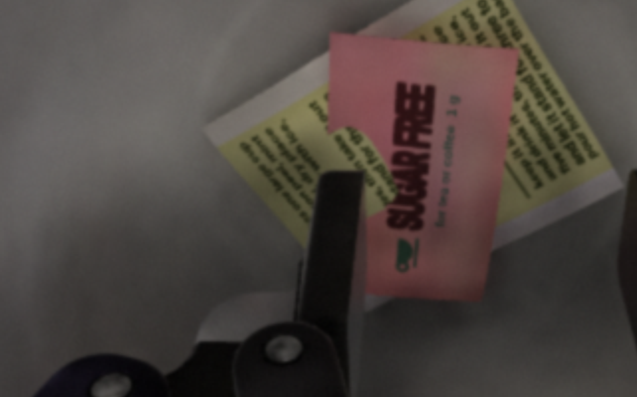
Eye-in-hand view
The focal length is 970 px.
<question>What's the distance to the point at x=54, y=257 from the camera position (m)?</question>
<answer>Around 0.187 m.</answer>
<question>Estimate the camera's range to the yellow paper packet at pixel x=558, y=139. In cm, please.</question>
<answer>Around 18.3 cm.</answer>
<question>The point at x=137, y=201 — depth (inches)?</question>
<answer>Around 7.6 in.</answer>
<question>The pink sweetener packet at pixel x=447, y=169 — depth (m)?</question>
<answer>Around 0.186 m.</answer>
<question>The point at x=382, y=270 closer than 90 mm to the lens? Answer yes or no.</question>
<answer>No.</answer>
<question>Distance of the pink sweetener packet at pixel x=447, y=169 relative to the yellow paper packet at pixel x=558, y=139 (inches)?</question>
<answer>Around 0.9 in.</answer>
